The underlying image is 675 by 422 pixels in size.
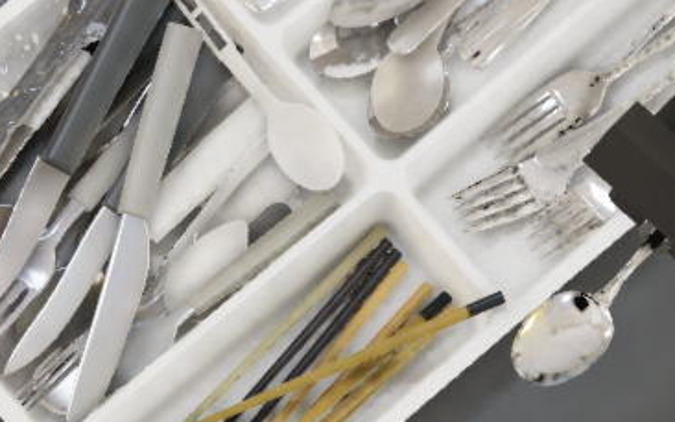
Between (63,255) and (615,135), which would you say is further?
(63,255)

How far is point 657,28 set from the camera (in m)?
1.939

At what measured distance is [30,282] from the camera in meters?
1.883

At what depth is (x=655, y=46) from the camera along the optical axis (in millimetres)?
1933

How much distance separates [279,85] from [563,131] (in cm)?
14.5

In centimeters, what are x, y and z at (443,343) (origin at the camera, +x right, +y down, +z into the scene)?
(5.3, 6.7, 190.6)

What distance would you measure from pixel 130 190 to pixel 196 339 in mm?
84

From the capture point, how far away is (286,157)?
190.4cm

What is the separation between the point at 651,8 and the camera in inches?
76.74

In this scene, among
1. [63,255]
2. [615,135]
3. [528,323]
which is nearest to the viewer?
[615,135]

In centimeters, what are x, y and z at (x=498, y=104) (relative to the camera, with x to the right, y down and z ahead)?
(8.1, -5.4, 191.7)

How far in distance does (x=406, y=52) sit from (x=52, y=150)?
0.613 feet

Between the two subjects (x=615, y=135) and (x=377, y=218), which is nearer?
(x=615, y=135)

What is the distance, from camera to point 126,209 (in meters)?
1.882

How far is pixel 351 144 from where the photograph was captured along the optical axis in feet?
6.191

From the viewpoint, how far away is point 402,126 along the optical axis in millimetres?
1912

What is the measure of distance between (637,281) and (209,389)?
22.3cm
